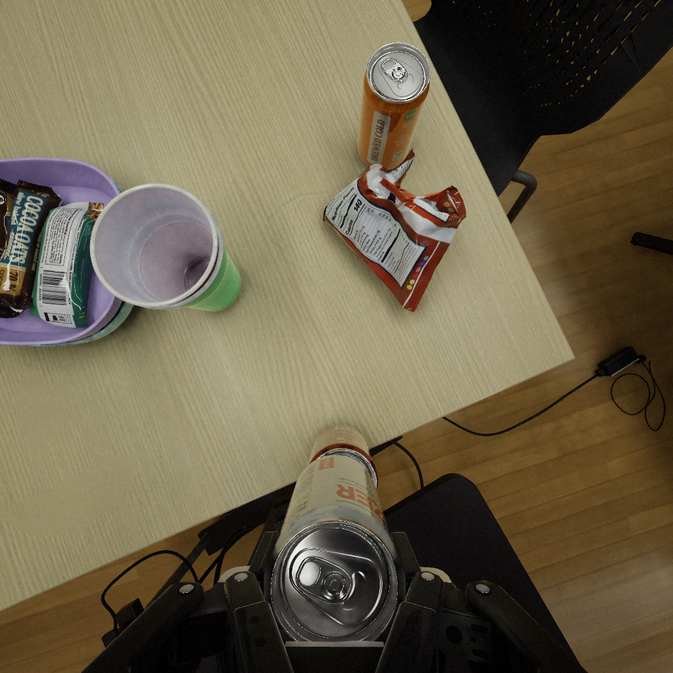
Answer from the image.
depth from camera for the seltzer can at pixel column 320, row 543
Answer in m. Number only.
0.15

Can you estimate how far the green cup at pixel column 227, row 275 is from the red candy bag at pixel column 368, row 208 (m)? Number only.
0.14

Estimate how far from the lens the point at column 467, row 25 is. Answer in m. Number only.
0.64

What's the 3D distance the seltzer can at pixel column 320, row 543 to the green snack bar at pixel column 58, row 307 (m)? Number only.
0.35

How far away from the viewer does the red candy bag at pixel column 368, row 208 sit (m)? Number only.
0.32

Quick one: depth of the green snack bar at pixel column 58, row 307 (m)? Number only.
0.34

